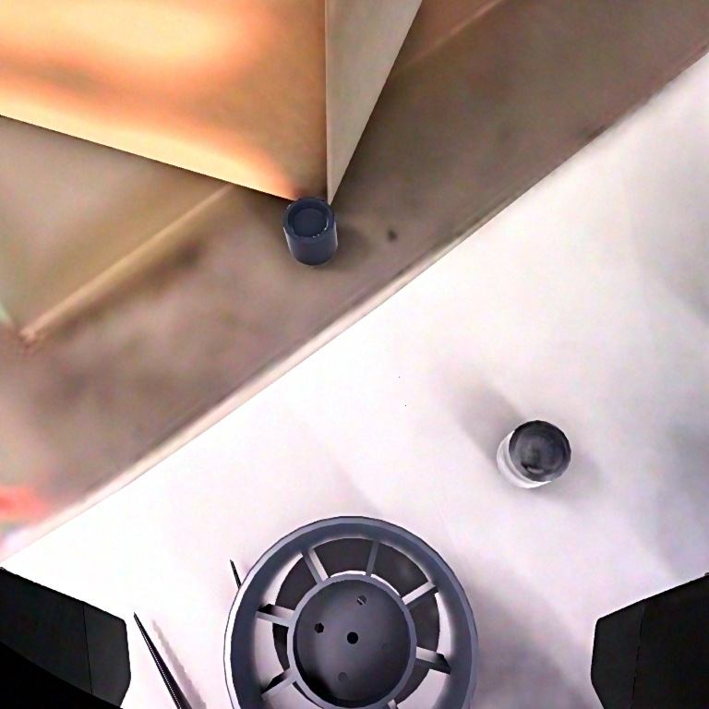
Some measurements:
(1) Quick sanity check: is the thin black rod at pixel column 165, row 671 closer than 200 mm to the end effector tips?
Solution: yes
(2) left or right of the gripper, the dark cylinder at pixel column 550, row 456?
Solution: right
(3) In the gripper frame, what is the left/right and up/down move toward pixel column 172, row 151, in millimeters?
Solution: 66 mm left, 86 mm up
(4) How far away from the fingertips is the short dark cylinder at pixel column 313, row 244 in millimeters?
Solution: 130 mm
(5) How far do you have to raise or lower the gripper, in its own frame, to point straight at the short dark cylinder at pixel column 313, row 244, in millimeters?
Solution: 54 mm up
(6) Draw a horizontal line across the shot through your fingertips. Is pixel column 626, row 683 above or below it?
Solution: below
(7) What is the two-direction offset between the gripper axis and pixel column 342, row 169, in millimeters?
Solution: 5 mm left, 80 mm up
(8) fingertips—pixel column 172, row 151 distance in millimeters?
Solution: 180 mm
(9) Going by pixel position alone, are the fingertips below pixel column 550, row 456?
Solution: yes
